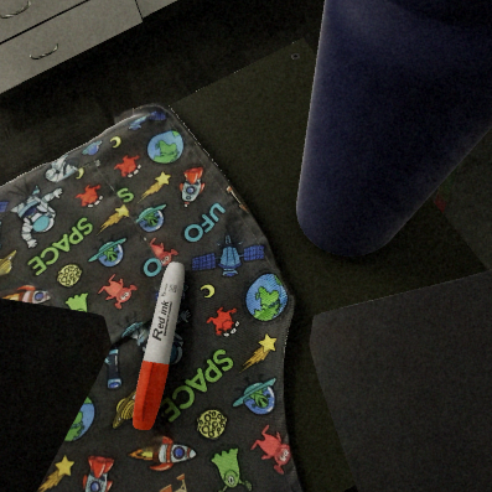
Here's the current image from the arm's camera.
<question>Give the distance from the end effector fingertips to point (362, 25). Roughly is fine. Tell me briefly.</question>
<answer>About 5 inches straight-line.</answer>
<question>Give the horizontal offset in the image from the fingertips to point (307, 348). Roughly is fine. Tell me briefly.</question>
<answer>From here, 3 inches right.</answer>
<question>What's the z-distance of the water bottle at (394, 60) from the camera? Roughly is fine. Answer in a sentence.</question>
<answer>That's 4 inches.</answer>
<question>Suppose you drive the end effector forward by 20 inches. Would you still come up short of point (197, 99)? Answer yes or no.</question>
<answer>no</answer>
